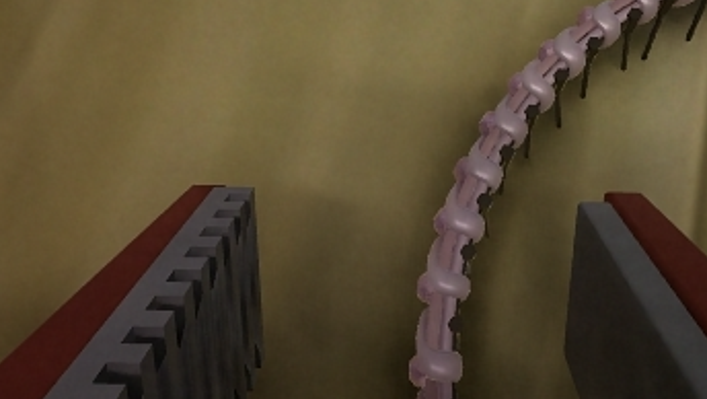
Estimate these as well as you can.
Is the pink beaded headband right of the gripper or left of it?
Right
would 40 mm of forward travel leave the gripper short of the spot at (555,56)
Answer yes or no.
No
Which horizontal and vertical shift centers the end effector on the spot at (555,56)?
19 mm right, 19 mm up
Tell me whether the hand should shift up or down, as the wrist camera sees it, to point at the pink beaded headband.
Up
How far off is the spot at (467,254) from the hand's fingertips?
13 mm
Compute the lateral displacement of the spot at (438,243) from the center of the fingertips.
3 mm right
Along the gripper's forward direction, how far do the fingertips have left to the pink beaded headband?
25 mm
